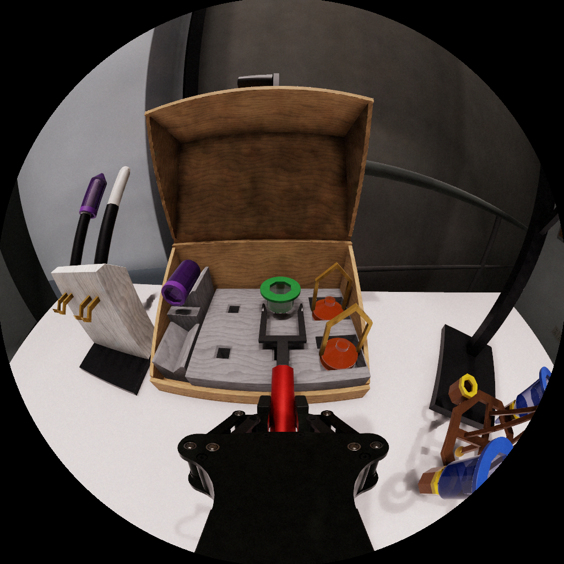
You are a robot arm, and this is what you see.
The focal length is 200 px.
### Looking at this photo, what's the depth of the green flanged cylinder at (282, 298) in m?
0.197 m

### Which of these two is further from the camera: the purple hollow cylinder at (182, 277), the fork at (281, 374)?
the purple hollow cylinder

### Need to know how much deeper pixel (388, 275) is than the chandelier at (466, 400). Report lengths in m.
0.689 m

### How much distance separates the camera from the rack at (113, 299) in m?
0.142 m

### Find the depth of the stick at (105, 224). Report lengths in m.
0.144 m

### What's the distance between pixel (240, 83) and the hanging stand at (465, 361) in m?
0.429 m

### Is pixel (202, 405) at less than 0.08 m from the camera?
nope

